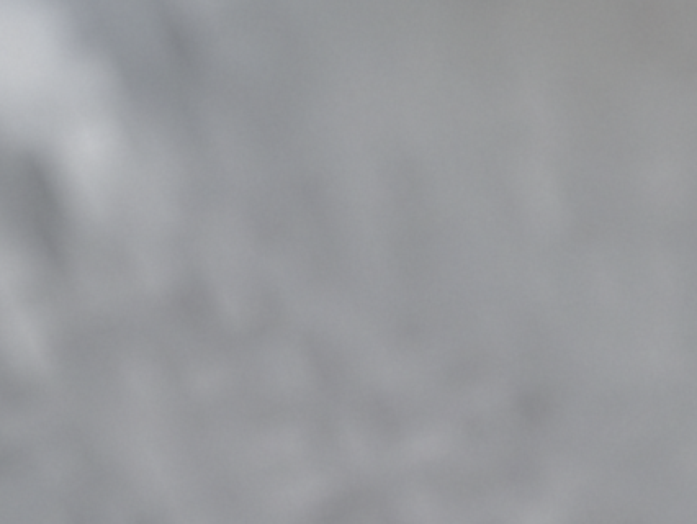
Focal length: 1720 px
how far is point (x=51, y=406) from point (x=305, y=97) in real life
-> 0.013 m.
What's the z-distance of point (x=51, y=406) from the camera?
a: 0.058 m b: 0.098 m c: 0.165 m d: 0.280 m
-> a: 0.058 m
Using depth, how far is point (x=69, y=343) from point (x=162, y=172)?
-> 0.007 m.
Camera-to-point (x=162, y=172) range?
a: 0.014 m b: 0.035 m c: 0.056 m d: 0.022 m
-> c: 0.056 m
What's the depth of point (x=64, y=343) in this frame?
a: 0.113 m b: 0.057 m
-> b: 0.057 m
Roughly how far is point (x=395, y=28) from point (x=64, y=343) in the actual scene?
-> 0.015 m.
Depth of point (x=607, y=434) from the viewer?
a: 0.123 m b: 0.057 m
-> b: 0.057 m
